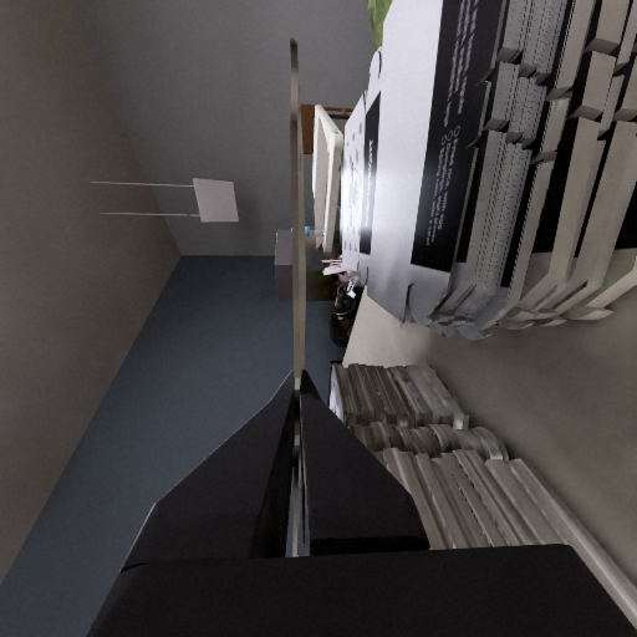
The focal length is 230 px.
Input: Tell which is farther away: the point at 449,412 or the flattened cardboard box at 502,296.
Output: The point at 449,412.
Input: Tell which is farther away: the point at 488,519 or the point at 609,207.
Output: The point at 488,519.
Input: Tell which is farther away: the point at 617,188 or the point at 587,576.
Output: The point at 617,188.
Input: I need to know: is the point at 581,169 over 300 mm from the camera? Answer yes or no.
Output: No.
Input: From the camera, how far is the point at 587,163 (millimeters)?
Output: 115 mm.
